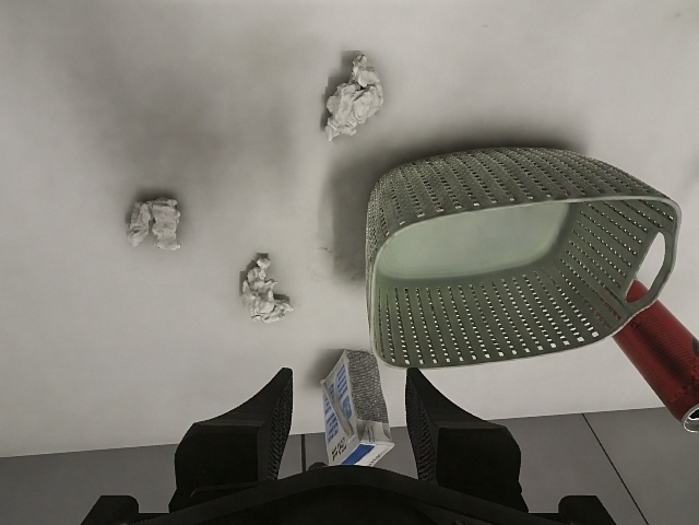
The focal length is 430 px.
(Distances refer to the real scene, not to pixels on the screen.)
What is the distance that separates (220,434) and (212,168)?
23.8 centimetres

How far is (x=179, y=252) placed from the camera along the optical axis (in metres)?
0.36

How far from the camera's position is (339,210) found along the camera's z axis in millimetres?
356

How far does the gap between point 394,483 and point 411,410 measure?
0.08 meters

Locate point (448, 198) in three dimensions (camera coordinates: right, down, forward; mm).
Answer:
(61, -40, 266)

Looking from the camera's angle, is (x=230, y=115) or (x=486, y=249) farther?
(x=486, y=249)

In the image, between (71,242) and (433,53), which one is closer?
(433,53)

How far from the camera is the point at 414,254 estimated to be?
15.40 inches

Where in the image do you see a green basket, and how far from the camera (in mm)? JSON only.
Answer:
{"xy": [484, 193], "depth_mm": 267}

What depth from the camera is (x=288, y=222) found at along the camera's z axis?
358 mm

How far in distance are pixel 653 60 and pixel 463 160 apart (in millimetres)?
155

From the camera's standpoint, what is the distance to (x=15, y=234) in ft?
1.09

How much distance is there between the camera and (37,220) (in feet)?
1.07

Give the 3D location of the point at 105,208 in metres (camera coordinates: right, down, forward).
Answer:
(-0.186, -0.041, 0.328)

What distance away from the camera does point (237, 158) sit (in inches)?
12.47

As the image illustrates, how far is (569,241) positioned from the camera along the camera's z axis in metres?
0.41

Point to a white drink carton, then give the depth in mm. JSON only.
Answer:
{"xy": [358, 439], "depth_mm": 389}

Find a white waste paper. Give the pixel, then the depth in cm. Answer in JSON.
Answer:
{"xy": [270, 307], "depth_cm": 36.5}

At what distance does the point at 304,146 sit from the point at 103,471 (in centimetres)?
46.3

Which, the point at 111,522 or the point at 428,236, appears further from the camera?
the point at 428,236
